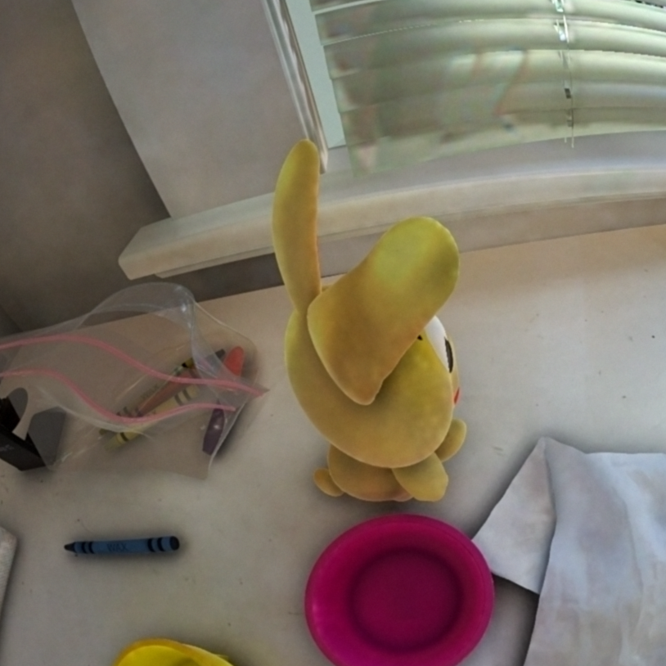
In this photo, of the yellow bunny toy located at [385, 395] and the clear plastic bag located at [86, 406], the more distant one is the clear plastic bag.
The distance from the camera to the blue crayon located at [148, 546] is 14.6 centimetres.
The spot at pixel [113, 251] lies at roughly 25.6 centimetres from the camera.
The camera is separated from the black clamp located at [25, 452] by 18.2 centimetres.
A string stretched from the blue crayon located at [148, 546] to the white cloth located at [615, 588] would measure 19.9 centimetres.
